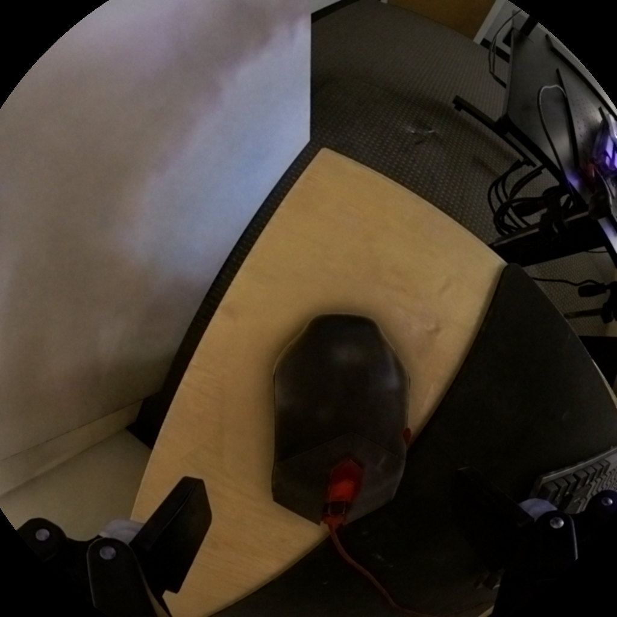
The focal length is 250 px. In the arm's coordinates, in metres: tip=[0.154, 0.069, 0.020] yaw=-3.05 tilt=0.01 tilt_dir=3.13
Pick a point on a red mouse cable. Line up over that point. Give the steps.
Red mouse cable: pixel (338, 547)
Going straight down, the gripper lands at: (328, 470)
Offset right in the picture ≈ 0.011 m
Offset up in the picture ≈ -0.090 m
Picture right, in the arm's axes = (cos(yaw), sin(yaw)) = (cos(-3.05), sin(-3.05)) = (-0.996, -0.091)
Picture up, in the arm's axes = (-sin(yaw), cos(yaw)) = (0.091, -0.996)
Move = offset right × picture right + offset up × picture up = 0.011 × (-0.996, -0.091) + (-0.090) × (0.091, -0.996) = (-0.019, 0.089) m
New position = tip + move = (0.154, 0.069) + (-0.019, 0.089) = (0.135, 0.158) m
Length of the move = √((-0.019)² + 0.089²) = 0.091 m
Lined up before the move (within 0.02 m)? 0.091 ≥ 0.02, so no
